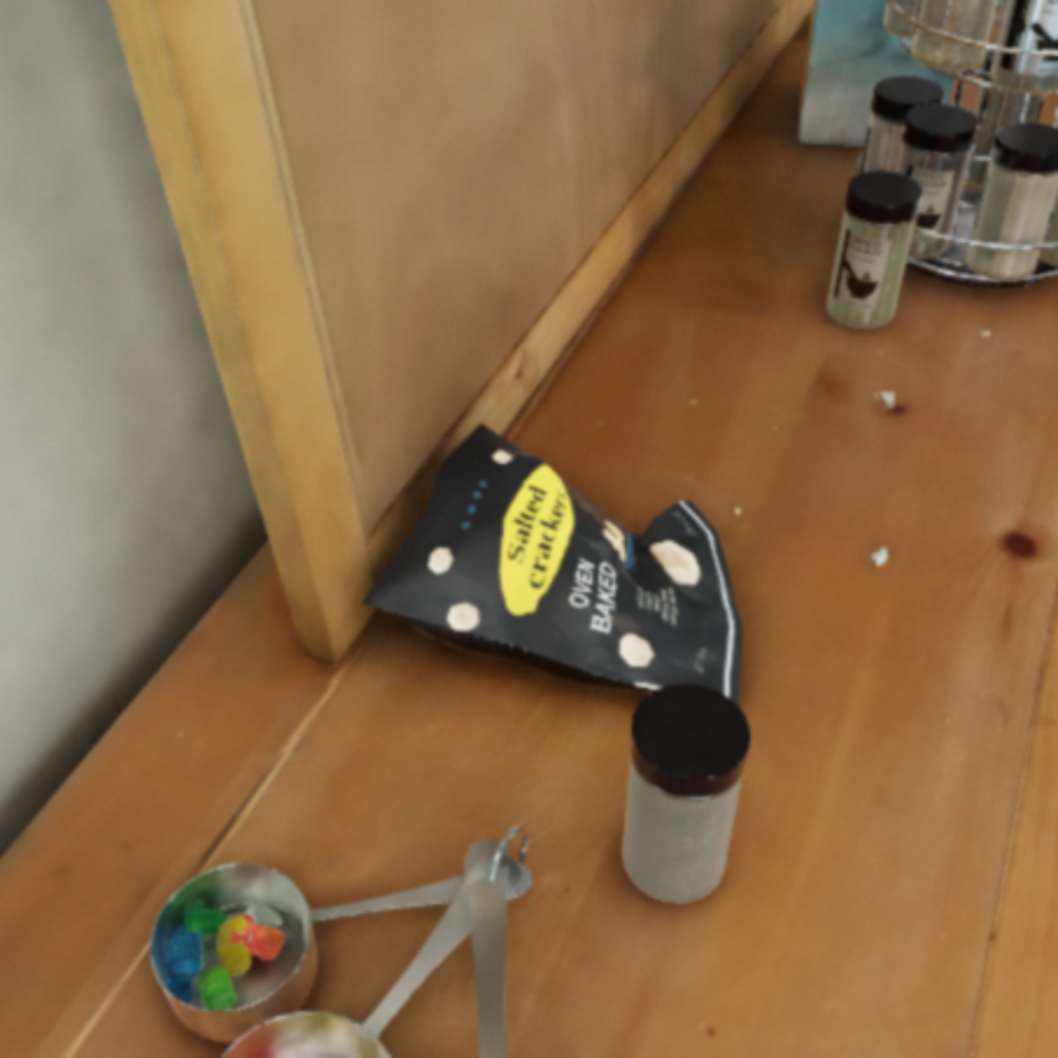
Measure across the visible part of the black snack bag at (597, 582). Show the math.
Real span: about 16.5 cm
Edge pixels: (422, 518), (743, 637)
Span in pixels = sqrt((743 - 422)^2 + (637 - 518)^2) = 342 px
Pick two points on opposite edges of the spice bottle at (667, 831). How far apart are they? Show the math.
Real span: about 4.1 cm
Edge pixels: (624, 824), (728, 842)
Span in pixels = sqrt((728 - 624)^2 + (842 - 824)^2) = 106 px
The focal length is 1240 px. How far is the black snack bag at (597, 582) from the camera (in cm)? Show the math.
Distance from the camera = focal length * real span / span in pixels = 1240 * 16.5 / 342 = 59.8 cm
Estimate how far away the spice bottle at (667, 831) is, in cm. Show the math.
Distance from the camera = focal length * real span / span in pixels = 1240 * 4.1 / 106 = 48.0 cm
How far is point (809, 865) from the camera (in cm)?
52.1
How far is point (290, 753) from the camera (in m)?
0.574
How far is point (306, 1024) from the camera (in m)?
0.452
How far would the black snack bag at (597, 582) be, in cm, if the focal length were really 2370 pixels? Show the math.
Distance from the camera = focal length * real span / span in pixels = 2370 * 16.5 / 342 = 114.3 cm
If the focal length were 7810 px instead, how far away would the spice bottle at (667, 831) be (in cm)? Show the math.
Distance from the camera = focal length * real span / span in pixels = 7810 * 4.1 / 106 = 302.1 cm
